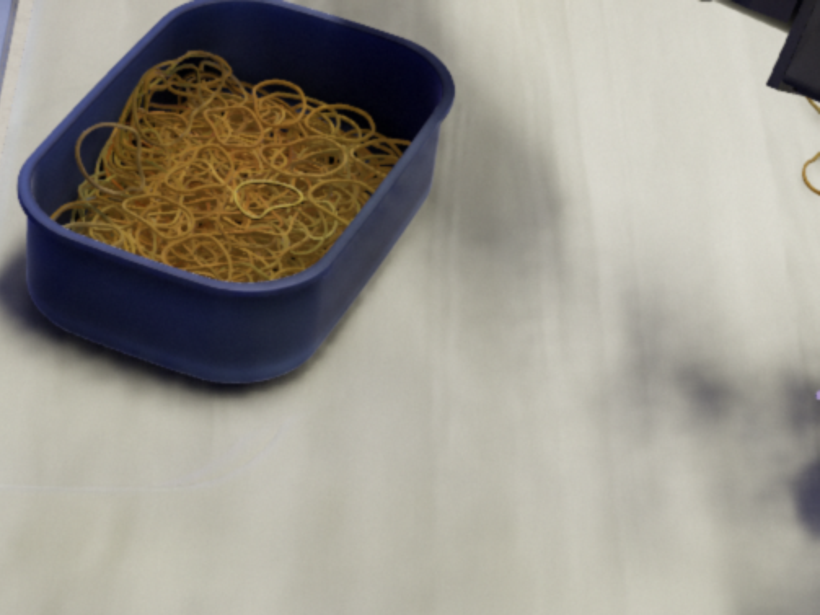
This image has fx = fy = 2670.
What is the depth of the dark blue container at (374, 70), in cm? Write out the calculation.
Actual span ≈ 18.2 cm
Edges: (57, 127), (397, 240)
Apparent span = sqrt((397 - 57)^2 + (240 - 127)^2) = 358 px
Depth = focal length * actual span / apparent span = 2670 * 18.2 / 358 = 135.7 cm
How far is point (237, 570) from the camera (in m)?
1.20
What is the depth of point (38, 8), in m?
1.55
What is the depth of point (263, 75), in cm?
147.5
